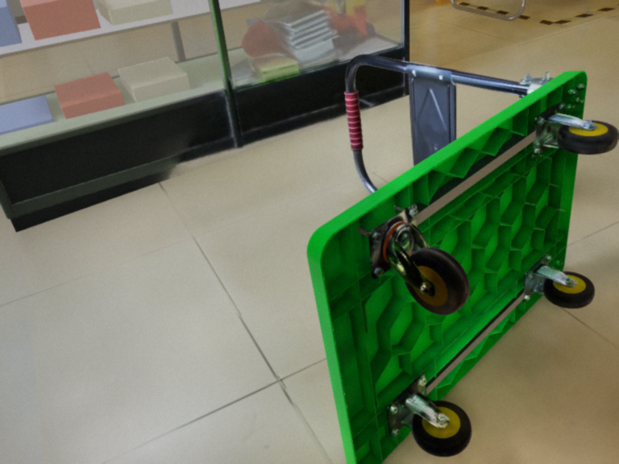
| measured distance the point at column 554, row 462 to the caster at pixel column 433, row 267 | 46 cm |
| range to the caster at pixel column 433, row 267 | 70 cm |
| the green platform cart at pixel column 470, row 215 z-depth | 88 cm |
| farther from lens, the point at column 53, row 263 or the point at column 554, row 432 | the point at column 53, row 263 |
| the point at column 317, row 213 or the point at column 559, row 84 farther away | the point at column 317, row 213 |
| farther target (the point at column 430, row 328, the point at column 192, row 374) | the point at column 192, row 374 |
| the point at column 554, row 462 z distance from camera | 90 cm |
